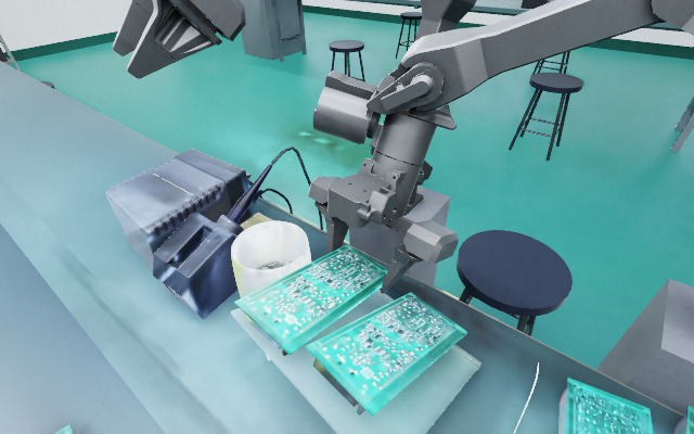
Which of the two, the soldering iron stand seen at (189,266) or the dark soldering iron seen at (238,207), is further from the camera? the dark soldering iron
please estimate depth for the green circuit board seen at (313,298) 383 mm
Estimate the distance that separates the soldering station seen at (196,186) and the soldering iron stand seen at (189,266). 143 mm
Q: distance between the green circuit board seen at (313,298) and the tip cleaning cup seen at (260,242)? 150 mm
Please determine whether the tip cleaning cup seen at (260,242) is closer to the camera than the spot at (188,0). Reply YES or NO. NO
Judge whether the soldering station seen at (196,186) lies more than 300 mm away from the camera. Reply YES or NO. YES
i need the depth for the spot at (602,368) 635 mm
